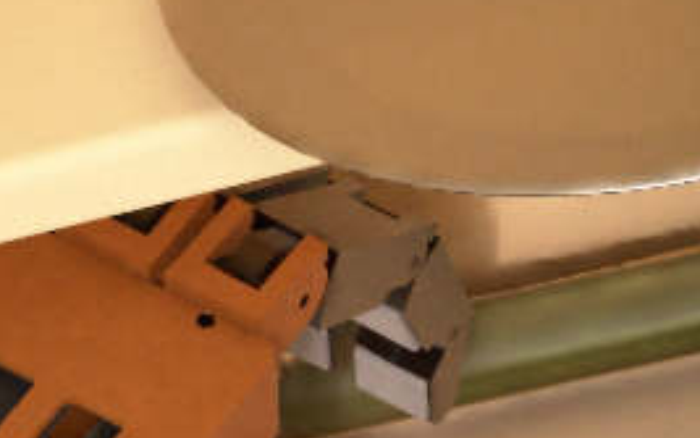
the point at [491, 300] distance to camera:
1043 mm.
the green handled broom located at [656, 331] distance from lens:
1030 mm.
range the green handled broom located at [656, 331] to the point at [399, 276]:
163 mm.
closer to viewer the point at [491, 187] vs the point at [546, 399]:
The point at [491, 187].
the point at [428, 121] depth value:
728 mm.
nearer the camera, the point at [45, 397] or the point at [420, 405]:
The point at [45, 397].
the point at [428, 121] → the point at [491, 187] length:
45 mm.
